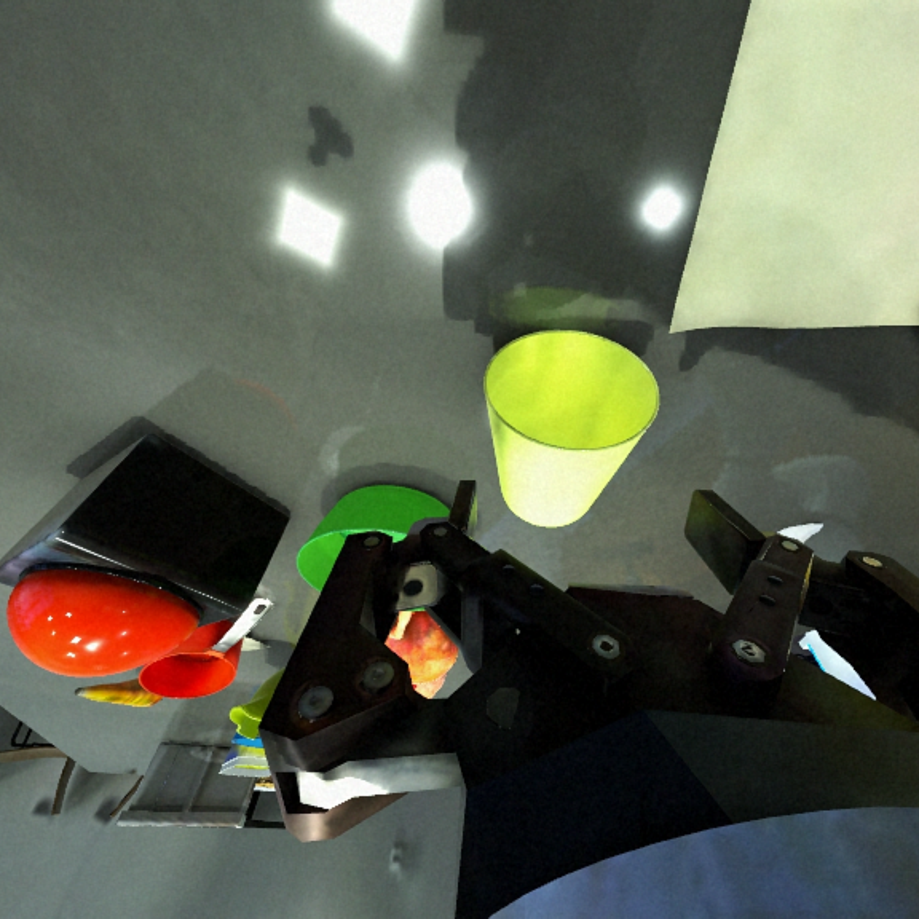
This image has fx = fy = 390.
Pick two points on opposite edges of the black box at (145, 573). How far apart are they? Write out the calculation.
True size: about 11.7 cm
Edges: (67, 493), (197, 627)
Size in the image = sqrt((197 - 67)^2 + (627 - 493)^2) = 187 px
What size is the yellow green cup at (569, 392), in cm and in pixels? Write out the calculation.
True size: about 9.1 cm
Edges: (501, 486), (609, 340)
Size in the image = sqrt((609 - 501)^2 + (486 - 340)^2) = 182 px
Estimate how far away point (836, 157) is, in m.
0.145
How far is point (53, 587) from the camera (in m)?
0.203
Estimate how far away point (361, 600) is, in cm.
8.6
